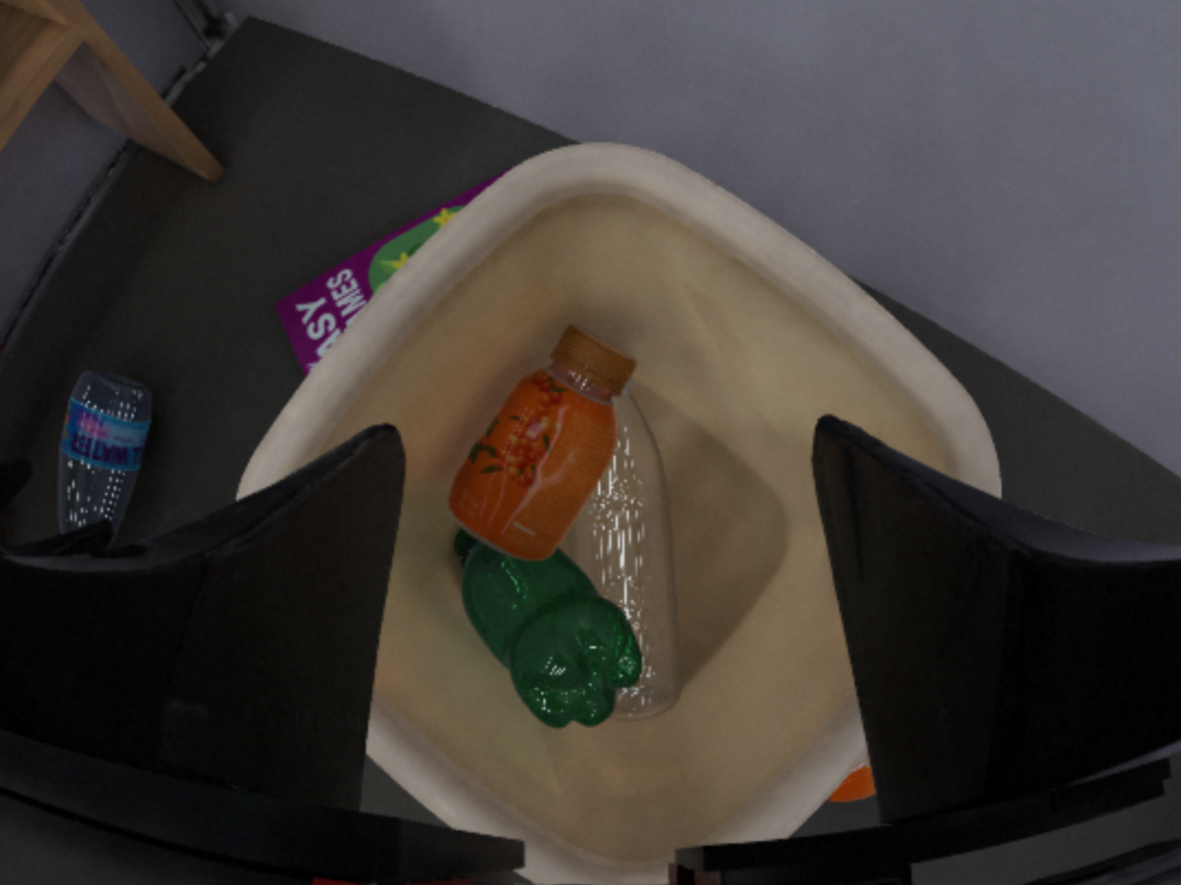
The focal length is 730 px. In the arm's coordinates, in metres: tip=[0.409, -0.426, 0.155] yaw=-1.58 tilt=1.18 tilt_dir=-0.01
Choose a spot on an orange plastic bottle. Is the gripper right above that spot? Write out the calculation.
Orange plastic bottle: at (553, 476)
Where the gripper would land: (616, 513)
Error right in the picture ≈ -0.030 m
Error up in the picture ≈ 0.016 m
Picture right, in the arm's axes = (cos(yaw), sin(yaw)) = (cos(-1.58), sin(-1.58)) = (-0.009, -1.000)
Picture up, in the arm's axes = (-sin(yaw), cos(yaw)) = (1.000, -0.009)
Move = error right · picture right + error up · picture up = -0.030 · (-0.009, -1.000) + 0.016 · (1.000, -0.009) = (0.016, 0.030) m
Target = tip + move = (0.409, -0.426) + (0.016, 0.030) = (0.425, -0.396) m
Length of the move = √(0.016² + 0.030²) = 0.034 m
Lined up (within 0.02 m)? 0.034 ≥ 0.02, so no
